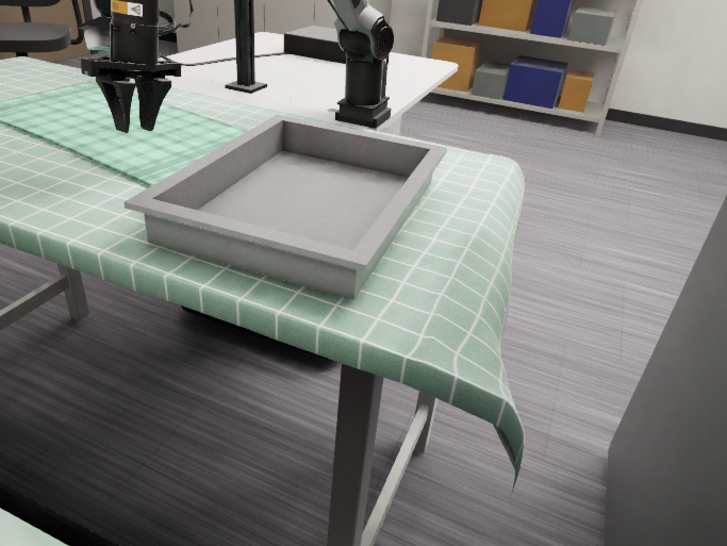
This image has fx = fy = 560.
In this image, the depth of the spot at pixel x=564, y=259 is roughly 2227 millimetres.
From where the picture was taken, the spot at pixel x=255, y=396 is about 1481 millimetres away.
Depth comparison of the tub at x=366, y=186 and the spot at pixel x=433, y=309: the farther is the tub at x=366, y=186.
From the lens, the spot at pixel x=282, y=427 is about 1402 millimetres away.
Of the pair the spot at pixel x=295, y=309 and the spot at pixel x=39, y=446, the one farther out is the spot at pixel x=39, y=446.
